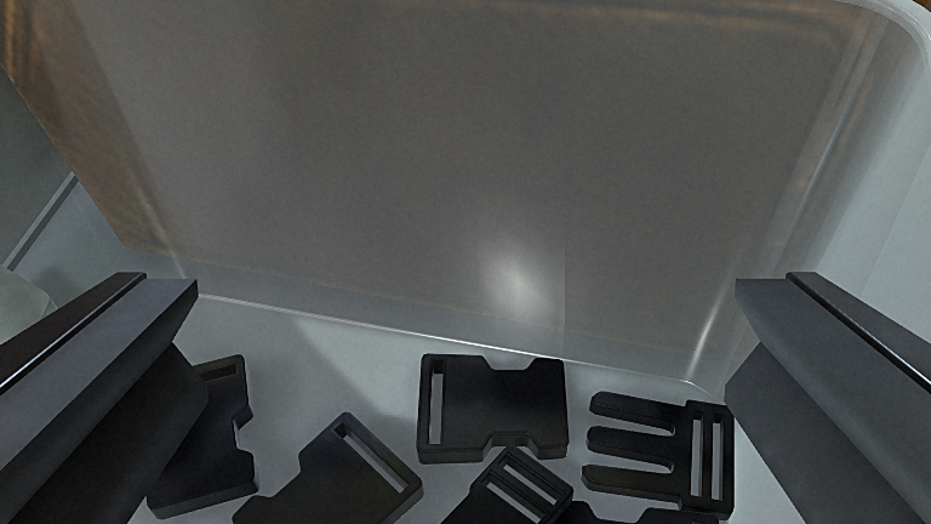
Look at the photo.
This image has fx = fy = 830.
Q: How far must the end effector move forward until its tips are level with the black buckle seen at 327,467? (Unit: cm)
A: I'd say 15.6 centimeters.
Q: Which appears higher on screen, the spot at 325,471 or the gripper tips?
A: In the photo, the gripper tips appear higher than the spot at 325,471.
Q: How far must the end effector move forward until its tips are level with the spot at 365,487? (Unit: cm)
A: I'd say 14.9 centimeters.
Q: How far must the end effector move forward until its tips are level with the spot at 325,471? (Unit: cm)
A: I'd say 15.5 centimeters.
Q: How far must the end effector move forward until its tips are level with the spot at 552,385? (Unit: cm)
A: I'd say 18.3 centimeters.
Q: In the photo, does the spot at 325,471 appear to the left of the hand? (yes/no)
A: yes
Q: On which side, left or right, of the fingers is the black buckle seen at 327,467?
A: The answer is left.
